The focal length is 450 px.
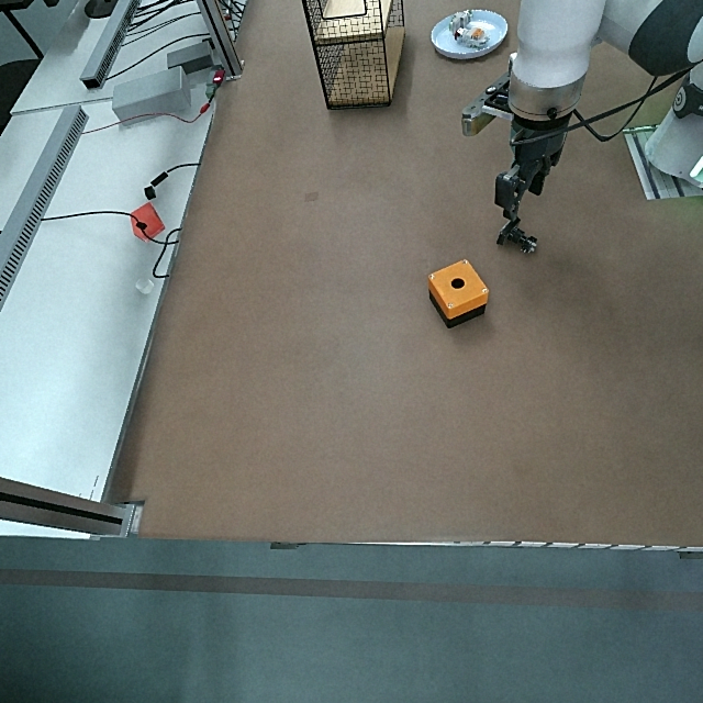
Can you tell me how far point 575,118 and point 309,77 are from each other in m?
0.671

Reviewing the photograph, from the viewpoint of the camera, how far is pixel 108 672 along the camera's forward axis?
1287 mm

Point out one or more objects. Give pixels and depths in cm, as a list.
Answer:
- light blue plate (444, 45): 114.3 cm
- wooden wire shelf (381, 60): 113.3 cm

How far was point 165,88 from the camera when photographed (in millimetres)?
1203

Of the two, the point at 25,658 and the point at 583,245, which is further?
the point at 25,658

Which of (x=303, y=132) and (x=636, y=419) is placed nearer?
(x=636, y=419)

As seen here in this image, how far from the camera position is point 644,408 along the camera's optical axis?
25.79 inches

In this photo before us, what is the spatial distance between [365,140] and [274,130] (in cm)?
24.2

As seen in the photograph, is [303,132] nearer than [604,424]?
No

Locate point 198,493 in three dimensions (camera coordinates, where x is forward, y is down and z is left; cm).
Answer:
(71.1, 22.5, 24.2)

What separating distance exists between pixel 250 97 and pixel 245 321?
70.6cm

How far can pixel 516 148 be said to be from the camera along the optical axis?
63.4cm

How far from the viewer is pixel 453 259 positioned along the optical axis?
0.836 meters

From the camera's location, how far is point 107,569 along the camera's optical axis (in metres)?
1.424

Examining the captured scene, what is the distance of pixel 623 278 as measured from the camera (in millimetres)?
758

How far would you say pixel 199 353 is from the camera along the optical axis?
32.93 inches

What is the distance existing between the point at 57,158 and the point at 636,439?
1443 millimetres

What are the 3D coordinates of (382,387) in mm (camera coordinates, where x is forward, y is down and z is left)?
(741, 59, -52)
